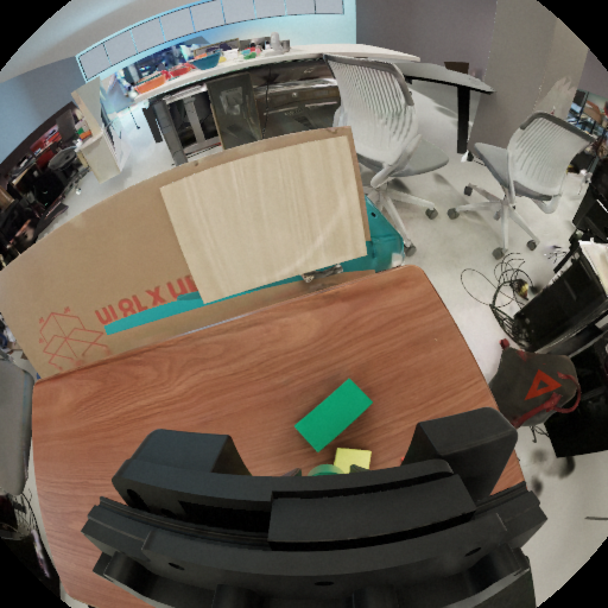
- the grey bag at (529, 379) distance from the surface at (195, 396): 101.0cm
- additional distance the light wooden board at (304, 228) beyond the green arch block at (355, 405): 10.1cm
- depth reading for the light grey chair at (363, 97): 73.3cm
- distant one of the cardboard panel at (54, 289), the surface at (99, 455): The cardboard panel at (54, 289)
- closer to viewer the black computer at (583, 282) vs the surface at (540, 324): The black computer at (583, 282)
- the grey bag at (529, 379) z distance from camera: 66.3cm
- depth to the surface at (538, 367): 64.9cm
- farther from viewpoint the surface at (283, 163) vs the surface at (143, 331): The surface at (143, 331)
